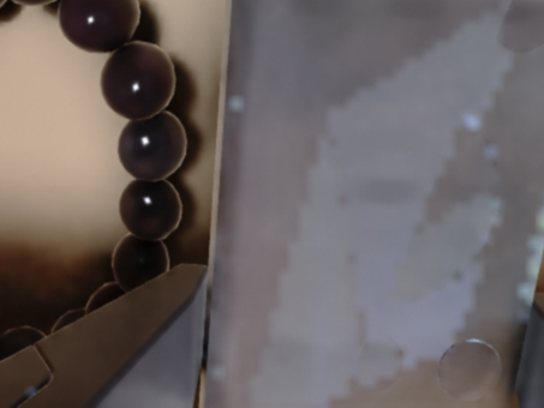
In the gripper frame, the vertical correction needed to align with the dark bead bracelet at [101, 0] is 0.042 metres up.
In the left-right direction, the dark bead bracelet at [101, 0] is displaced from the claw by 0.037 metres to the left.
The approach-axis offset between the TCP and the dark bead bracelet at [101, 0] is 0.016 metres.
